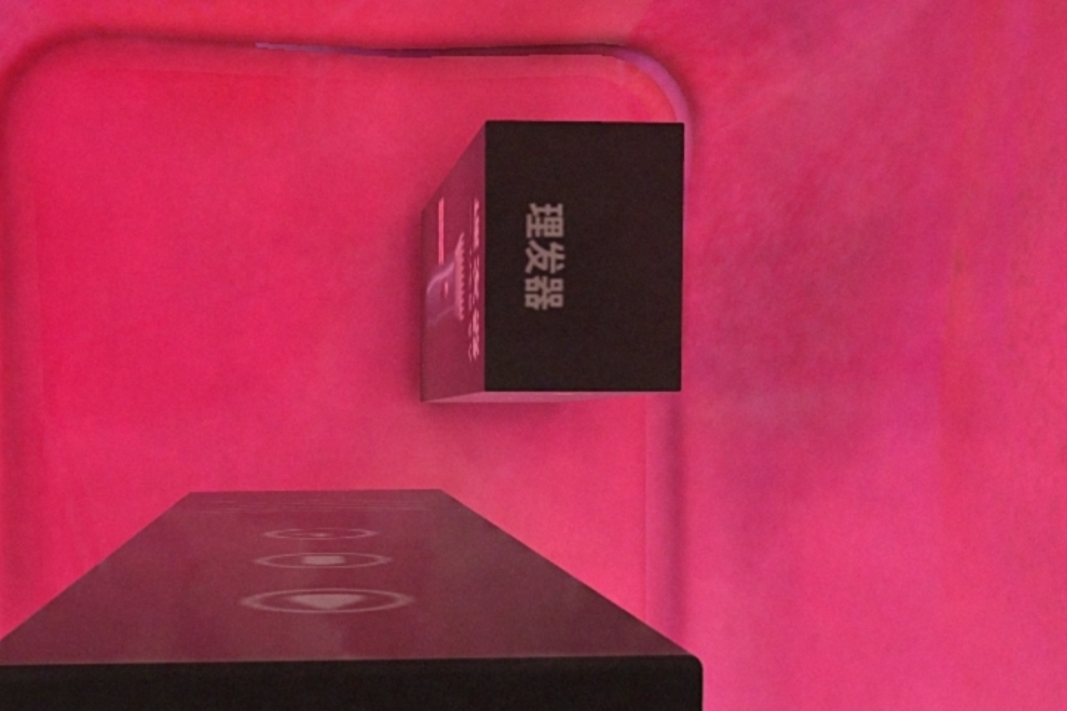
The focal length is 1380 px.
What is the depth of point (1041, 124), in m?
0.361
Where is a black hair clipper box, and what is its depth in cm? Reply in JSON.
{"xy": [522, 277], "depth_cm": 42.0}
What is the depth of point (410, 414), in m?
0.599
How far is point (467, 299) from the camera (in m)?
0.455
